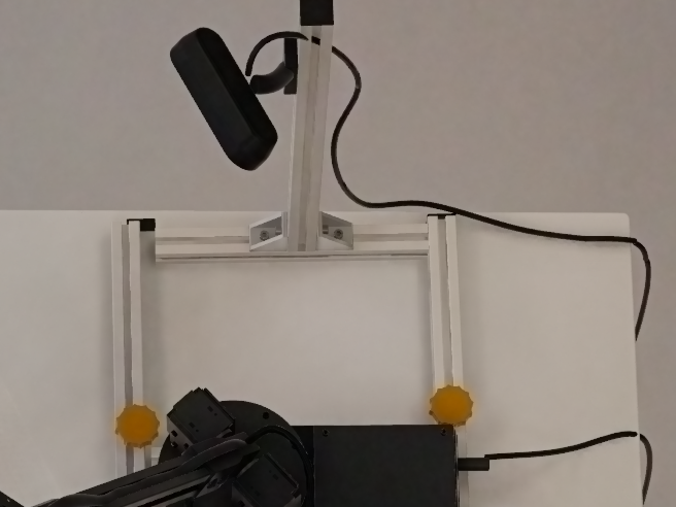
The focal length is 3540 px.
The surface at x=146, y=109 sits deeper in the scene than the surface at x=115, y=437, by 3.0 feet.
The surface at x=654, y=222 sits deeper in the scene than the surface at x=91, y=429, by 2.8 feet.
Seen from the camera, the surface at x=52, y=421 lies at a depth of 7.9 feet.
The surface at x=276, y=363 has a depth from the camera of 8.0 feet.
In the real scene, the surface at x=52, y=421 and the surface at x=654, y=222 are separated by 3.3 feet, point to point.
